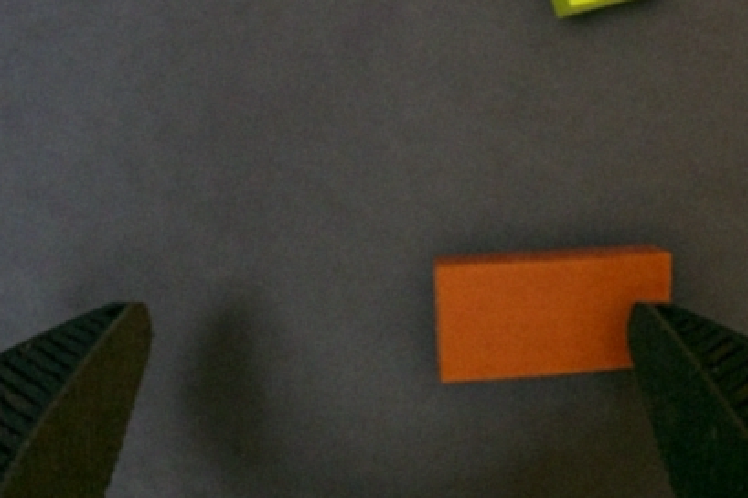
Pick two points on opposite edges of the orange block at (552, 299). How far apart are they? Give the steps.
True span ~ 3.0 cm
Edges: (550, 250), (557, 373)
Span in the image = sqrt((557 - 550)**2 + (373 - 250)**2) = 123 px
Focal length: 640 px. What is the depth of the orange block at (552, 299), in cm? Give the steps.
Distance from the camera = focal length * true span / span in the image = 640 * 3.0 / 123 = 15.6 cm
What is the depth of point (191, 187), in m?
0.158
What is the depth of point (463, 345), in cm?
14.6
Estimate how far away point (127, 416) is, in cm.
10.5
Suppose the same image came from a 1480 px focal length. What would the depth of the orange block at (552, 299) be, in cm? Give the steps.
Distance from the camera = focal length * true span / span in the image = 1480 * 3.0 / 123 = 36.1 cm
